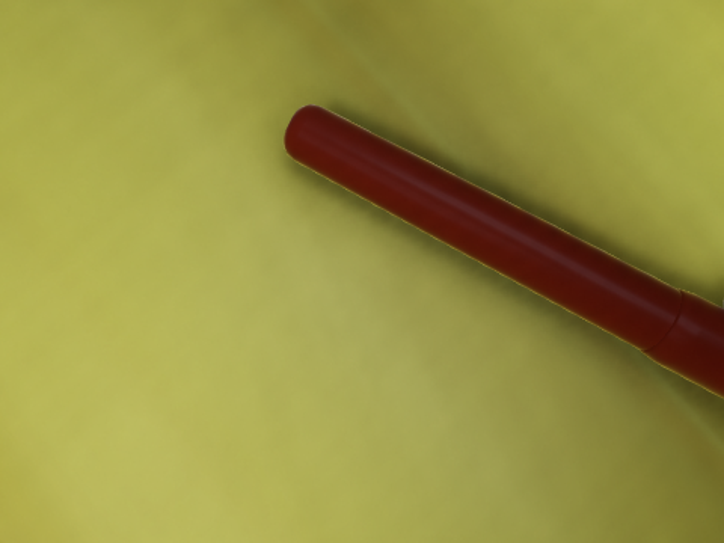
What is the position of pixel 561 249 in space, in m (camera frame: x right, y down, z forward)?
(0.036, -0.004, 0.098)

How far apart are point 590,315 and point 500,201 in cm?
2.7

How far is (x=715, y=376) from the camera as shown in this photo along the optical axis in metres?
0.096

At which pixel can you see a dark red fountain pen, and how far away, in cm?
(370, 174), 10.2 cm

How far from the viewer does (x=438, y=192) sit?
0.100 metres

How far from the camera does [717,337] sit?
3.70 inches

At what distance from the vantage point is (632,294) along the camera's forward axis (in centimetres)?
9.6

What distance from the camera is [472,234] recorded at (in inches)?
3.94

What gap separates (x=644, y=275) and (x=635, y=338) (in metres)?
0.012

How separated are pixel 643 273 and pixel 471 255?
0.102ft

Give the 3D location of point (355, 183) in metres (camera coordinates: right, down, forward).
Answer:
(-0.001, -0.017, 0.104)

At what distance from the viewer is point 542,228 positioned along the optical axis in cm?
10.0

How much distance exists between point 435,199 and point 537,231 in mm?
19

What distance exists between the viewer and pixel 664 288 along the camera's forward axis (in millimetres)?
98

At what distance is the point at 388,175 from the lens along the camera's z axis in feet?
0.332
